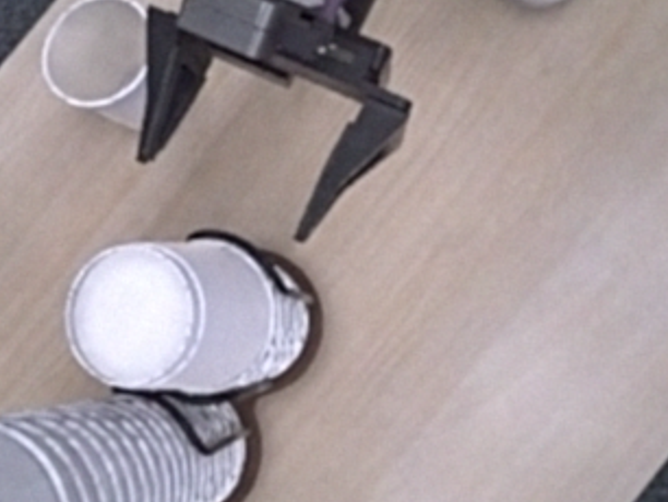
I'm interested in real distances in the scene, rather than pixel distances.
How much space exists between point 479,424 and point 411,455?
5.1cm

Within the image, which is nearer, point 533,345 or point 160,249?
point 160,249

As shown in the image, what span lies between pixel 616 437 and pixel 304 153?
0.28 meters

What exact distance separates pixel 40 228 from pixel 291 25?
38.7 cm

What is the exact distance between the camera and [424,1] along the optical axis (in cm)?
53.5

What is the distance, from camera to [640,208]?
1.643 feet

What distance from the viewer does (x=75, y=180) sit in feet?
1.80

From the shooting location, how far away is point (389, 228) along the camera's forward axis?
517 mm

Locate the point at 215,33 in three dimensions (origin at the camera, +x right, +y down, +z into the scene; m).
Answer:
(-0.048, -0.088, 0.253)

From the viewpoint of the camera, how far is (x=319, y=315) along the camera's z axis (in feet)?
1.65

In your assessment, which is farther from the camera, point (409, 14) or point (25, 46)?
point (25, 46)

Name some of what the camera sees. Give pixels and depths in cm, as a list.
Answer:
- white paper cup [151,291]: 28.6 cm
- double cup holder [245,407]: 50.1 cm

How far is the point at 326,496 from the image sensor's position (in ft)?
1.64

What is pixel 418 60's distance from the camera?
20.87 inches

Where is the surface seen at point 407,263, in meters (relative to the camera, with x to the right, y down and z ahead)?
(0.051, 0.006, 0.513)

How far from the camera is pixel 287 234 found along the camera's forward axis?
20.65 inches

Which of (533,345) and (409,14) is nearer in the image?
(533,345)

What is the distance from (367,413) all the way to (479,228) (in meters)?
0.16
